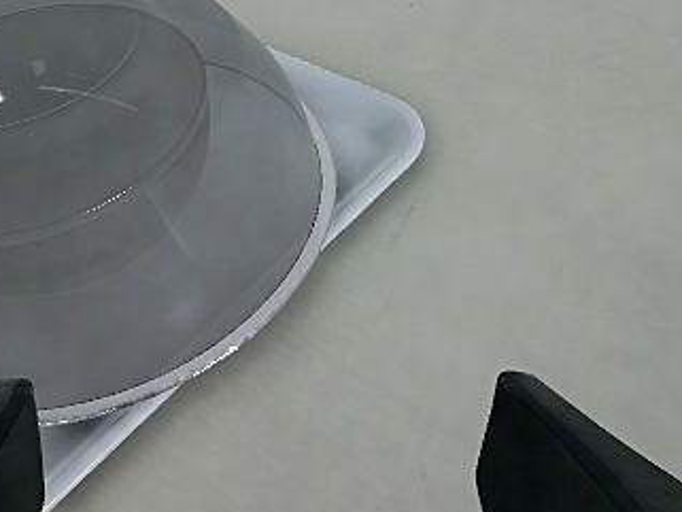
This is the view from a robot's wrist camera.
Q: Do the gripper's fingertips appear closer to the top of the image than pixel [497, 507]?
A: Yes.
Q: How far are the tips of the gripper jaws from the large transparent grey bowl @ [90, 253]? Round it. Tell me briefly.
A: Around 0.15 metres, I'd say.
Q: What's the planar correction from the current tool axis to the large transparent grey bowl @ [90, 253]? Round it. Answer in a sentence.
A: Move 0.05 metres to the left and 0.03 metres down.
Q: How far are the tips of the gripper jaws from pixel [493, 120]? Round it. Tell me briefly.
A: Around 0.29 metres, I'd say.
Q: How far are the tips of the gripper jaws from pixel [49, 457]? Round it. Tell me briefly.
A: Around 0.18 metres, I'd say.
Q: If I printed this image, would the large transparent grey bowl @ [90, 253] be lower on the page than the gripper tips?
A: No.
